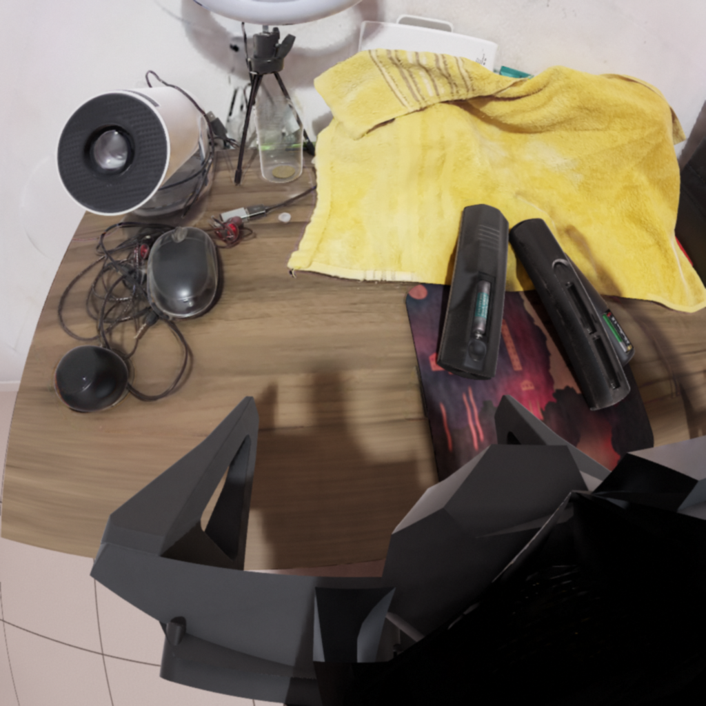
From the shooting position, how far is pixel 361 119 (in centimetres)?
31.5

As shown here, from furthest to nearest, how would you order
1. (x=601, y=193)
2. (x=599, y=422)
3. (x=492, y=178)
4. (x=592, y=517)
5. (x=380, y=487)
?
(x=601, y=193) → (x=492, y=178) → (x=599, y=422) → (x=380, y=487) → (x=592, y=517)

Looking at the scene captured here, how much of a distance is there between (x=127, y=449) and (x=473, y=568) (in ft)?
0.883

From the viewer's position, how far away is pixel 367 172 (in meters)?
0.327

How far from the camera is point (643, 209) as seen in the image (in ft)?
1.119

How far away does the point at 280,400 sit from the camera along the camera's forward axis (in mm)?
249

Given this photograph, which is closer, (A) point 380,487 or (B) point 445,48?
(A) point 380,487

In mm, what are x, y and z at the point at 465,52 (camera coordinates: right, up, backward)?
(131, 351, -301)

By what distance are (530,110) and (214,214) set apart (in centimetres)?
38.1

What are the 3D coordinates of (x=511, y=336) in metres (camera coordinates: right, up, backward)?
(0.138, 0.014, -0.290)

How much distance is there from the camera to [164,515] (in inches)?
2.84

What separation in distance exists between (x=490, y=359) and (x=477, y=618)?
0.849 feet

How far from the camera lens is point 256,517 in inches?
8.18

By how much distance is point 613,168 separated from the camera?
1.115ft

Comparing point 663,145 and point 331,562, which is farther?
point 663,145

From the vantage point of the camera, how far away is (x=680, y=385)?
11.41 inches

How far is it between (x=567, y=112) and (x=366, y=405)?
417mm
